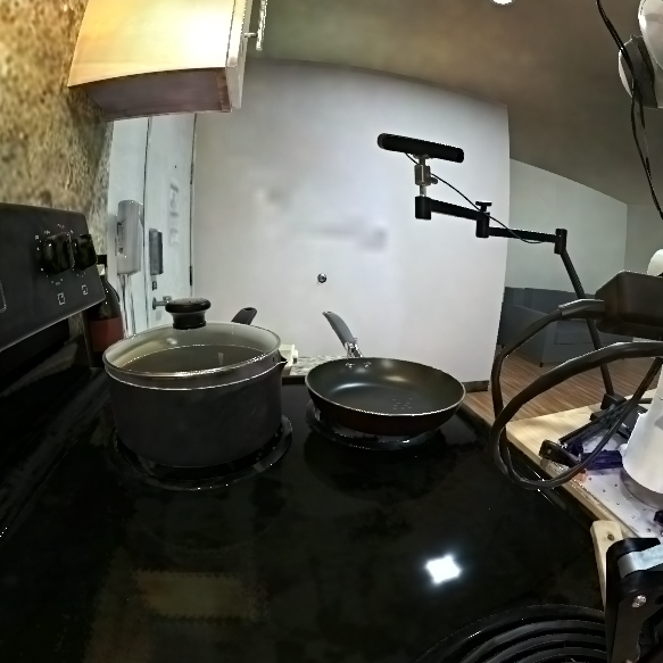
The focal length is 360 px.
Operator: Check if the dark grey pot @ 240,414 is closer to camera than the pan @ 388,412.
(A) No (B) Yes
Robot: (B) Yes
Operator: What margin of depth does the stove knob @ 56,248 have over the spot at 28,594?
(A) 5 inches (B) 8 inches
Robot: (B) 8 inches
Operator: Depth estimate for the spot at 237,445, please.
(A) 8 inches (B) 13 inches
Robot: (B) 13 inches
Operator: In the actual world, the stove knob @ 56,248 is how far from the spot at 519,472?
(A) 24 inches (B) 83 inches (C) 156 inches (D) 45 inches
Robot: (A) 24 inches
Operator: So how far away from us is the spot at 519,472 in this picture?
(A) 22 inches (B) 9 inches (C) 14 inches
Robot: (C) 14 inches
